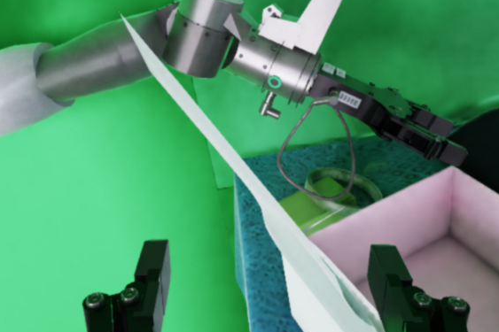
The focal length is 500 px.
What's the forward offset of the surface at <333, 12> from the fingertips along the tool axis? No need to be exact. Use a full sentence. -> Counting only the direction the gripper points, the surface at <333, 12> is ahead of the jaw tips by 31 centimeters.
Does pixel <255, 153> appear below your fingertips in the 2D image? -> No.
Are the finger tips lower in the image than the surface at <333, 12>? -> Yes.
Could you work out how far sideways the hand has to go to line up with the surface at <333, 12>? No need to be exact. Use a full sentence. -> The horizontal offset in the image from the tool tip to the surface at <333, 12> is 8 centimeters to the right.
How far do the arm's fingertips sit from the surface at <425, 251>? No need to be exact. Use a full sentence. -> The distance from the fingertips to the surface at <425, 251> is 37 centimeters.
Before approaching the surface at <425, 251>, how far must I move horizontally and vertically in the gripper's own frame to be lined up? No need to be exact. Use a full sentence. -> Aligning the claw with the surface at <425, 251> in gripper coordinates takes 18 centimeters to the right and 20 centimeters down.
